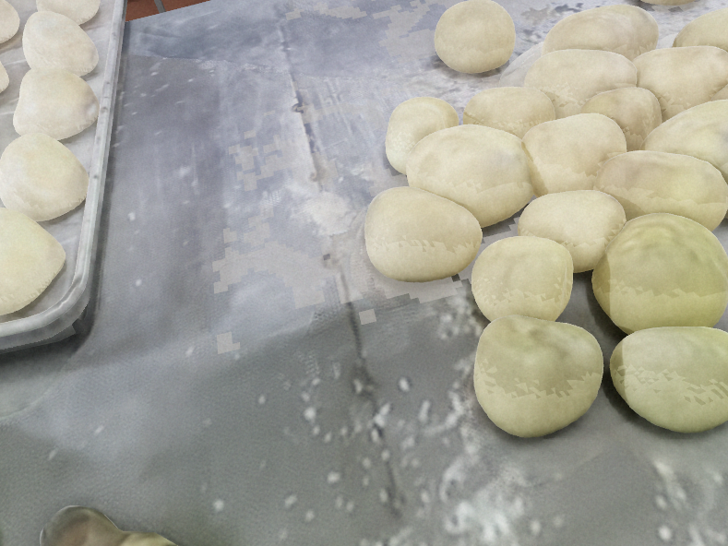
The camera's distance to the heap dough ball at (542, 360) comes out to 0.299 metres.
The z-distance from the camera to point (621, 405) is 0.326 metres.
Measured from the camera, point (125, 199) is 0.479 metres away.
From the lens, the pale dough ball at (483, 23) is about 0.479 metres away.
